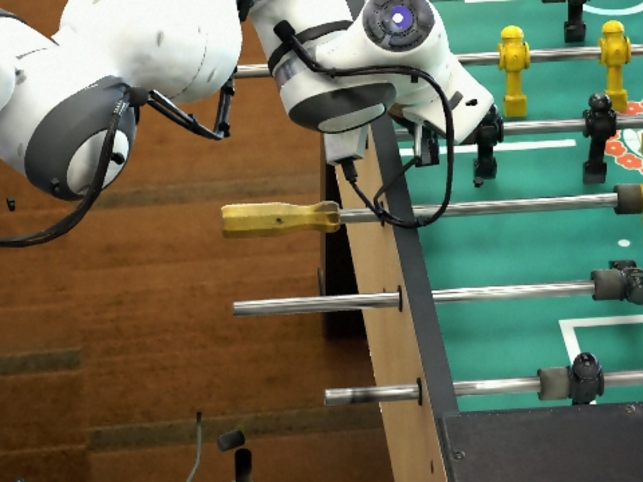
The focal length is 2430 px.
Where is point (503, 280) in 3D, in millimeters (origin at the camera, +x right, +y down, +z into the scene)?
(196, 43, 2625)

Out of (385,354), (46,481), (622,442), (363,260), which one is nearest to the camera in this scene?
(622,442)

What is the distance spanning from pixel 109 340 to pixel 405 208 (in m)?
1.27

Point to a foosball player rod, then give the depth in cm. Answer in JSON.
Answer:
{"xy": [587, 366], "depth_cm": 233.8}

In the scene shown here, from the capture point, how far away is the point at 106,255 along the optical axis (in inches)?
154.06

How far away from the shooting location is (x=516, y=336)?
2546 mm

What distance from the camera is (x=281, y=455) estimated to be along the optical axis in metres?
3.52

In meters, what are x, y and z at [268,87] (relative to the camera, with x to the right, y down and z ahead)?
(-0.094, -0.273, 4.319)

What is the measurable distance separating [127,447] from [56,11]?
125.3 cm

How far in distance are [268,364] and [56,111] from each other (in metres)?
1.63

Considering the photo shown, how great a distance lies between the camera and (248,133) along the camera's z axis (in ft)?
13.78

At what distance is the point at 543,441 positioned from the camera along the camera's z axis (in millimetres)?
2240

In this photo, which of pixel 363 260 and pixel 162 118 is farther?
pixel 162 118

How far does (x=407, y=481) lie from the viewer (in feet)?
8.23

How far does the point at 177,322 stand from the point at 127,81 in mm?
1650

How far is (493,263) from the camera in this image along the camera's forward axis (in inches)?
104.34

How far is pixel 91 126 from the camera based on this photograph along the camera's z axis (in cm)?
209.6

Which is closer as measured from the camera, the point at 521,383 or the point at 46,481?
the point at 521,383
